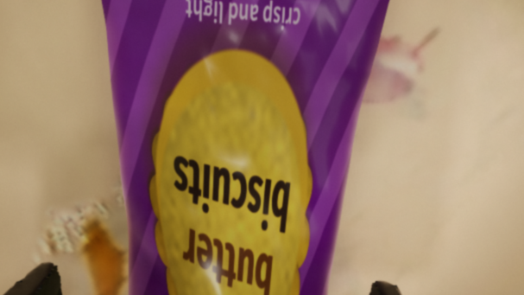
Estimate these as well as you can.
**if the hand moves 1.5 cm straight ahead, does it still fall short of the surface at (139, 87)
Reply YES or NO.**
YES

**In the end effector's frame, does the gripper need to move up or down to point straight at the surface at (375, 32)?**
To aim directly at the surface at (375, 32), the end effector must shift, in its own frame, up.

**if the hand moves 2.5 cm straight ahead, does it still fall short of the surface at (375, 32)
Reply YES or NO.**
YES

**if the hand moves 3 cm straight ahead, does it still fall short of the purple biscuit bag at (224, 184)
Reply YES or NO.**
NO

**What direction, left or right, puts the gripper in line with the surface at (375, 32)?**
In this image, the surface at (375, 32) sits on the gripper's right.

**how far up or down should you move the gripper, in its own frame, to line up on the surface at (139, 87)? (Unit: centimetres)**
The TCP, moving up or down in the end effector's frame to center on the surface at (139, 87), needs to go 4 cm up.

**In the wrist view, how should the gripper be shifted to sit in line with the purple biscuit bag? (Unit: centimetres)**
Relative to where the gripper currently aims, the purple biscuit bag lies 0 cm to the right and 2 cm up.

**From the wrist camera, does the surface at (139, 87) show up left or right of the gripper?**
The surface at (139, 87) is positioned to the gripper's left.

